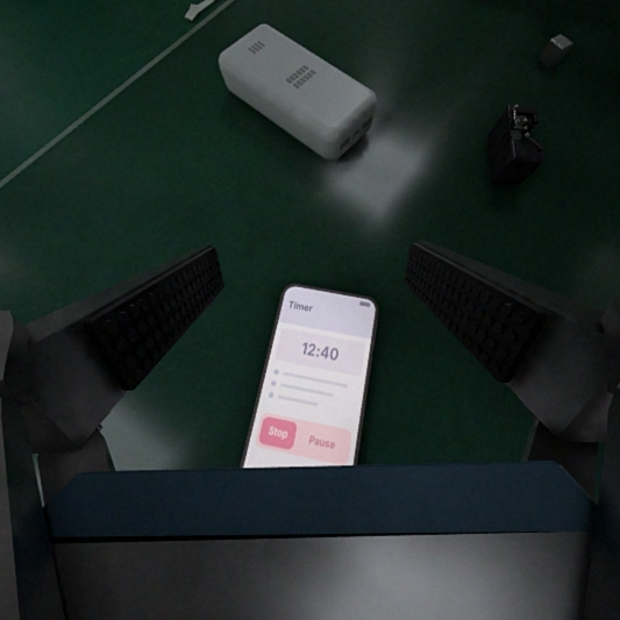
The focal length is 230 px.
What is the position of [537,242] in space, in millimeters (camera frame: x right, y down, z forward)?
(201, -55, 207)

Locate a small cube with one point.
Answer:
(561, 44)

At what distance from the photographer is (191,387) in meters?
0.176

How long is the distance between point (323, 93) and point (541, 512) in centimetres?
29.1

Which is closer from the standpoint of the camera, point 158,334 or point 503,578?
point 503,578

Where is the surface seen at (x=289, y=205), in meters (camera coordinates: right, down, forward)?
(-0.019, -0.092, 0.227)

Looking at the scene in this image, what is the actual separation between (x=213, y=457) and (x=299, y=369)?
88mm

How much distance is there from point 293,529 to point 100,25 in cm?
51.6

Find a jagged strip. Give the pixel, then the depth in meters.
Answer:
[192,11], 0.314 meters

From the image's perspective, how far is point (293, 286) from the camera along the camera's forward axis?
191 mm

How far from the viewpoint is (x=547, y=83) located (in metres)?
0.267

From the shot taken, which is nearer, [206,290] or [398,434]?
[206,290]

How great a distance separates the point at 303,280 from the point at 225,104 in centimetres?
21.7

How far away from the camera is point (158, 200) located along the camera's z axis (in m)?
0.233

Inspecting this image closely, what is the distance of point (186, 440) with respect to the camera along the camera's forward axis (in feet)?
0.537

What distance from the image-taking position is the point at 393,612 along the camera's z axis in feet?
0.039

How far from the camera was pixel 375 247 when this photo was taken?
0.690 ft

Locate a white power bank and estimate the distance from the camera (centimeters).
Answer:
(277,62), 24.0 centimeters

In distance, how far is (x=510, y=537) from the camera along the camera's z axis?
1.5 centimetres

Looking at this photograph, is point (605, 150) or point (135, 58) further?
point (135, 58)
